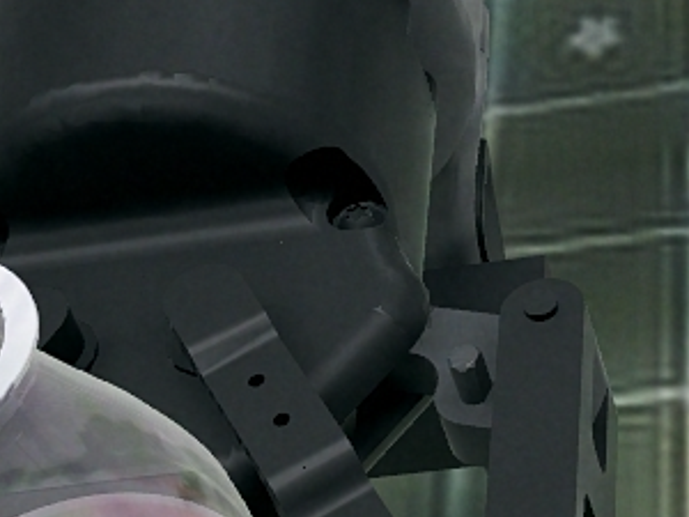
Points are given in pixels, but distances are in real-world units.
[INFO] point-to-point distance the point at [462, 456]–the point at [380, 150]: 5.2 cm
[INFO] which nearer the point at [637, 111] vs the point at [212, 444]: the point at [212, 444]
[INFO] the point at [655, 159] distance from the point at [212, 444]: 26.0 cm
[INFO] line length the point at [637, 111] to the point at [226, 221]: 24.0 cm
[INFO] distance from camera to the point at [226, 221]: 41.3 cm
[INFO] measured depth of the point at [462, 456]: 38.8 cm
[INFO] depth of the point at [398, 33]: 43.5 cm
